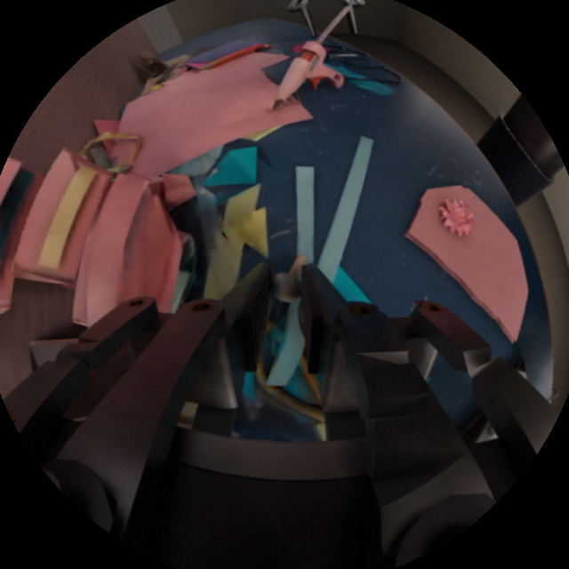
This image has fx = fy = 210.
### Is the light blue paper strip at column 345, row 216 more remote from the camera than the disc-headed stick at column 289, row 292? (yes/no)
yes

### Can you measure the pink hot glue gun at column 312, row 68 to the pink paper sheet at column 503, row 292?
36.3 centimeters

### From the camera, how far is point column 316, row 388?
15.5 centimeters

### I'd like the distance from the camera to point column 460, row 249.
16.3 centimeters

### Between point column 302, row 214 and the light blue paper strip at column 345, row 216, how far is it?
4.0 centimeters

